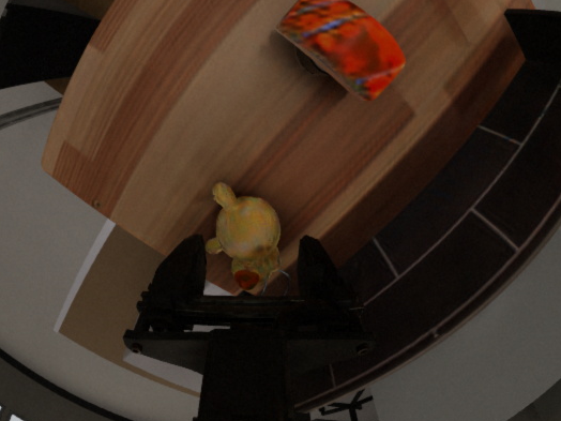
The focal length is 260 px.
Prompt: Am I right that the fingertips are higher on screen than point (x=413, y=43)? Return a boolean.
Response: False

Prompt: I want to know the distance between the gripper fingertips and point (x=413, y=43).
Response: 0.17m

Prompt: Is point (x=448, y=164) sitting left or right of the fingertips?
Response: Right

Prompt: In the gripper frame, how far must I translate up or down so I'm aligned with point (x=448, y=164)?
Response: 0.04m up

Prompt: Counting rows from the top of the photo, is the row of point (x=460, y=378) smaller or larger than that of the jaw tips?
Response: Larger

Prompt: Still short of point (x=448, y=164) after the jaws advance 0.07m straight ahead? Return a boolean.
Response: False

